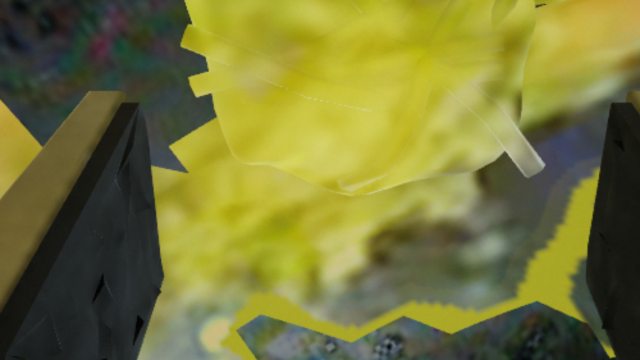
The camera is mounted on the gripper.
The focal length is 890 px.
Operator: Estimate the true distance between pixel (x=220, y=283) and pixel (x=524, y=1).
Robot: Estimated: 2.8 inches.
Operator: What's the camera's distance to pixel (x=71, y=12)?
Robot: Pixel (x=71, y=12) sits about 5.5 inches away.
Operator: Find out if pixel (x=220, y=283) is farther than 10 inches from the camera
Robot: No.
